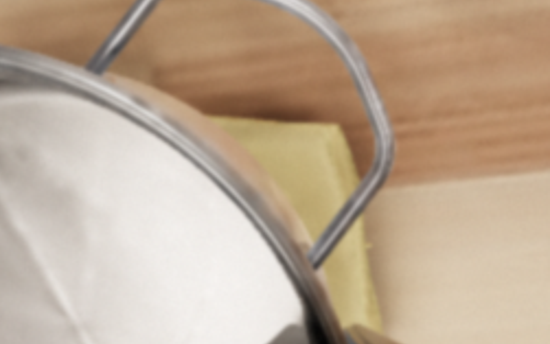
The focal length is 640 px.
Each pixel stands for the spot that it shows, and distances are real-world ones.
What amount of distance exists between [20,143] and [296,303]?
0.051 meters

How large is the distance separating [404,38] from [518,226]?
4.2cm

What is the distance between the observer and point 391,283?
13.0cm

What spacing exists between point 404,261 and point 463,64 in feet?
0.132

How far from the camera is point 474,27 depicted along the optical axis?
116mm

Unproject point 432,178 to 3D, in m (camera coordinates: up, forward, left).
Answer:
(-0.001, 0.124, -0.030)

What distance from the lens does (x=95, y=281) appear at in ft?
0.356

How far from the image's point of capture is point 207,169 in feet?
0.226

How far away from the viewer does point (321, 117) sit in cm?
12.5

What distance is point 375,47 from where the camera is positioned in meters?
0.120

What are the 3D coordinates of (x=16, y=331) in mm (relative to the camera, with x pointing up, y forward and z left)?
(-27, 113, 44)

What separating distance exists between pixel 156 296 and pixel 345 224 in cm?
4.5

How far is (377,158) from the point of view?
0.237ft

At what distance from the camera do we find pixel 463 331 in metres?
0.129

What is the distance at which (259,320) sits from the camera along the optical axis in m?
0.105

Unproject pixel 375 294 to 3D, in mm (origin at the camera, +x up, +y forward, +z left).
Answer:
(-24, 131, -20)

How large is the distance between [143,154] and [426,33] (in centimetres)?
5.7
